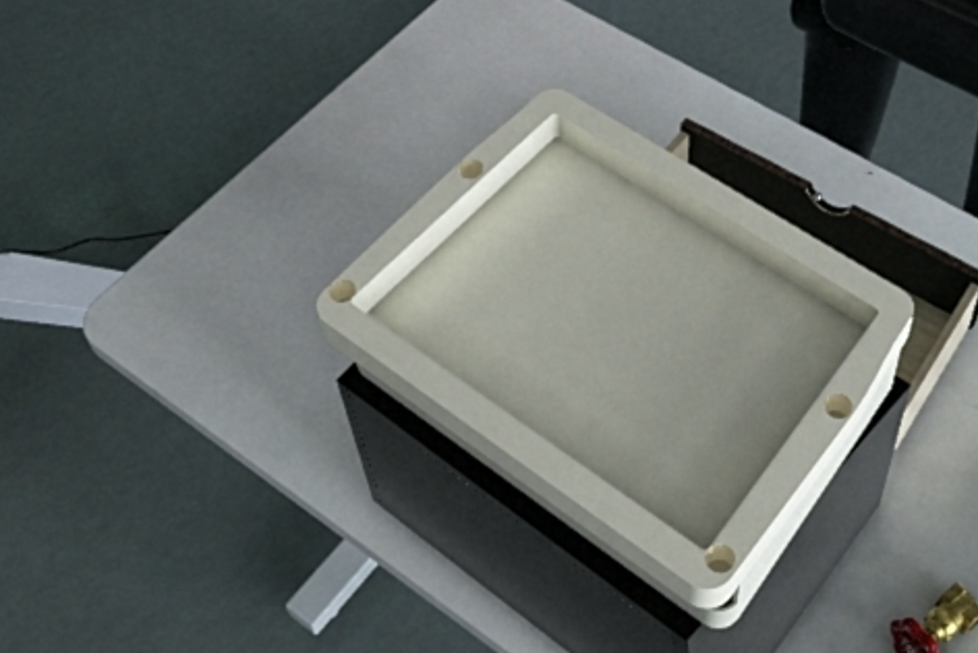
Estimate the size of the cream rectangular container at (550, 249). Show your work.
True span ~ 36.2 cm
Edges: (430, 190), (830, 476)
Apparent span = sqrt((830 - 430)**2 + (476 - 190)**2) = 492 px
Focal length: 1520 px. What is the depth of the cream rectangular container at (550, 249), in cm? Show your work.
Depth = focal length * true span / apparent span = 1520 * 36.2 / 492 = 111.8 cm
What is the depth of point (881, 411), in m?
1.141
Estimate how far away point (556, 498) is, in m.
1.002
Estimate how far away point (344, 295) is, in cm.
110.4
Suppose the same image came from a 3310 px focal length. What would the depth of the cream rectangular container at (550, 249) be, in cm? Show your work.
Depth = focal length * true span / apparent span = 3310 * 36.2 / 492 = 243.5 cm
